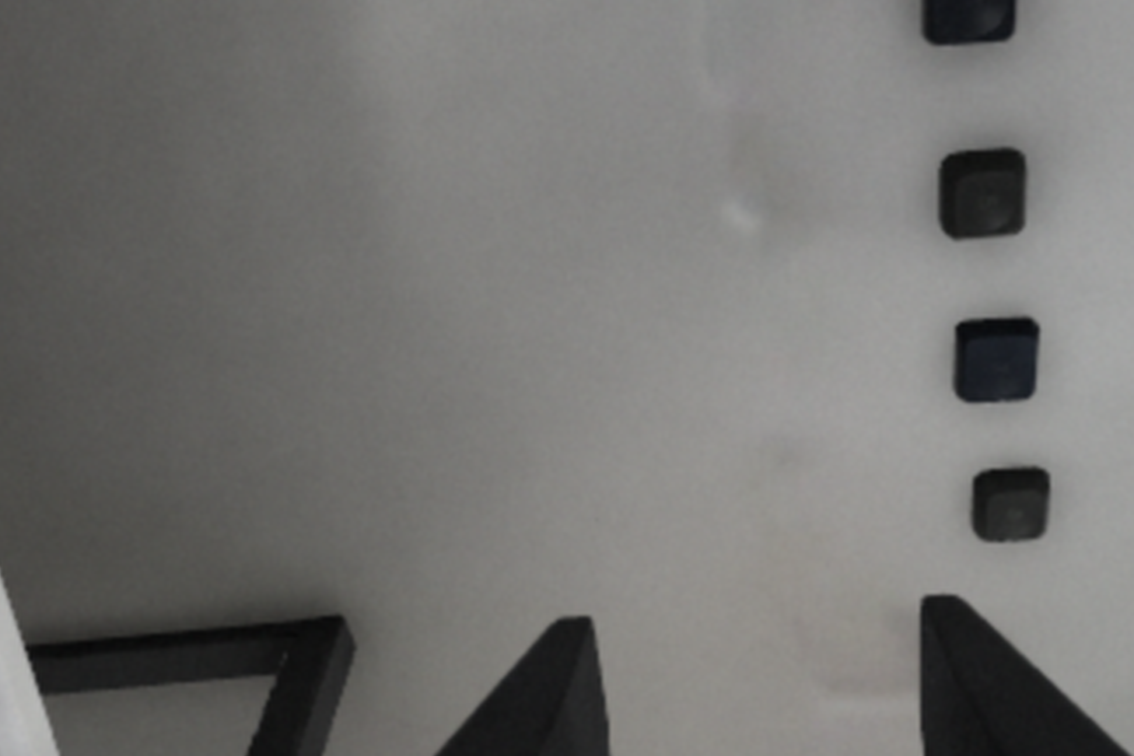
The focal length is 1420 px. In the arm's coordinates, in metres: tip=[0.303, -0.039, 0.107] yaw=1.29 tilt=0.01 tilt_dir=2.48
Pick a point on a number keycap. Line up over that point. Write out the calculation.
Number keycap: at (978, 362)
Spot straight below the gripper: (724, 34)
Gap right in the image ≈ 0.049 m
Gap up in the image ≈ -0.073 m
Image right, in the arm's axes = (cos(yaw), sin(yaw)) = (cos(1.29), sin(1.29)) = (0.277, 0.961)
Image up, in the arm's axes = (-sin(yaw), cos(yaw)) = (-0.961, 0.277)
Move = gap right × image right + gap up × image up = 0.049 × (0.277, 0.961) + (-0.073) × (-0.961, 0.277) = (0.084, 0.027) m
Target = tip + move = (0.303, -0.039) + (0.084, 0.027) = (0.387, -0.012) m
Length of the move = √(0.084² + 0.027²) = 0.088 m
Already lined up (within 0.02 m)? 0.088 ≥ 0.02, so no
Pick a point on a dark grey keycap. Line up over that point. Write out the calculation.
Dark grey keycap: at (1002, 180)
Spot straight below the gripper: (724, 34)
Gap right in the image ≈ 0.054 m
Gap up in the image ≈ -0.031 m
Image right, in the arm's axes = (cos(yaw), sin(yaw)) = (cos(1.29), sin(1.29)) = (0.277, 0.961)
Image up, in the arm's axes = (-sin(yaw), cos(yaw)) = (-0.961, 0.277)
Move = gap right × image right + gap up × image up = 0.054 × (0.277, 0.961) + (-0.031) × (-0.961, 0.277) = (0.045, 0.043) m
Target = tip + move = (0.303, -0.039) + (0.045, 0.043) = (0.348, 0.004) m
Length of the move = √(0.045² + 0.043²) = 0.062 m
Already lined up (within 0.02 m)? 0.062 ≥ 0.02, so no
